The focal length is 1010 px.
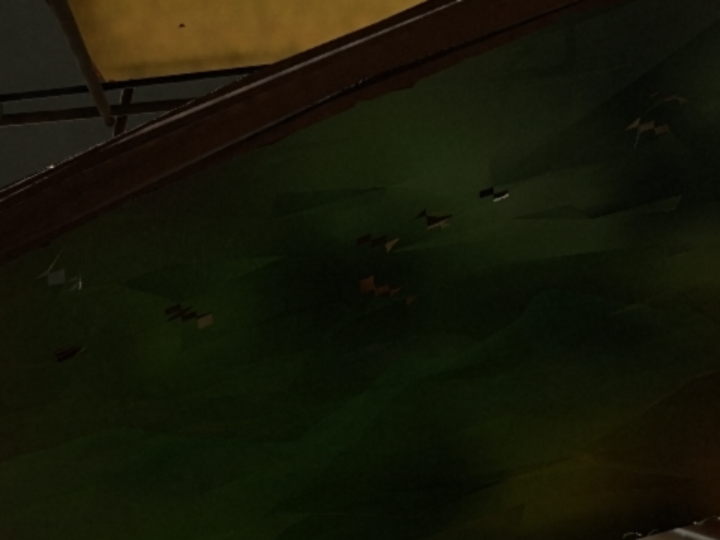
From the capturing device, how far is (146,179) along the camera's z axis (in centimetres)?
13.7

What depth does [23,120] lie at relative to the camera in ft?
1.375

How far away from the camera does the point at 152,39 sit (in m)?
0.361

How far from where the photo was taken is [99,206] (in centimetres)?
13.7

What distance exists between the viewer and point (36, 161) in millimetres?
813

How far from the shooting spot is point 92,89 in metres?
0.377

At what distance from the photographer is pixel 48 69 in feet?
2.689
